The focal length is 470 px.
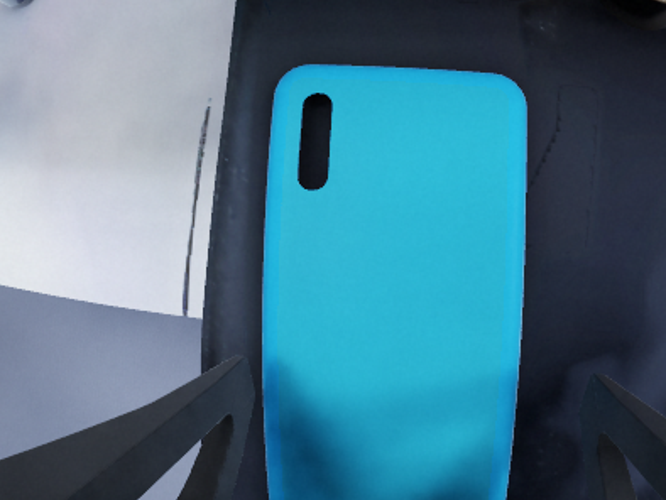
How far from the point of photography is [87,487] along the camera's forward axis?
2.14 inches

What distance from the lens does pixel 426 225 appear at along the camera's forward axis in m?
0.12

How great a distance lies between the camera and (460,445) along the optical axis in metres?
0.11

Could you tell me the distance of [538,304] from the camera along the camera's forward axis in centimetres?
11.8

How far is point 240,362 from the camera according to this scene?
108 mm

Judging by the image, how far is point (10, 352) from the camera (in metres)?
1.23

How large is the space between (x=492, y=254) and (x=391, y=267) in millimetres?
26

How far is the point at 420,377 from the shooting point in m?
0.12

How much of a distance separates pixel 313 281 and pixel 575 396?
0.08 metres

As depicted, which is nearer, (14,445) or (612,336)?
(612,336)

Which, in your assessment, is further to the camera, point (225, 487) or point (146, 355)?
point (146, 355)

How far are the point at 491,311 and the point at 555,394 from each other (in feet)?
0.11

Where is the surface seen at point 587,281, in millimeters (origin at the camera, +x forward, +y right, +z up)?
(116, 70, -10)

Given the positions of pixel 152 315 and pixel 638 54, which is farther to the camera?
pixel 152 315

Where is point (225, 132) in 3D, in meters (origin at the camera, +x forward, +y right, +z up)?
(0.134, -0.033, 0.034)

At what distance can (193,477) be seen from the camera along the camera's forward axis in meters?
0.10
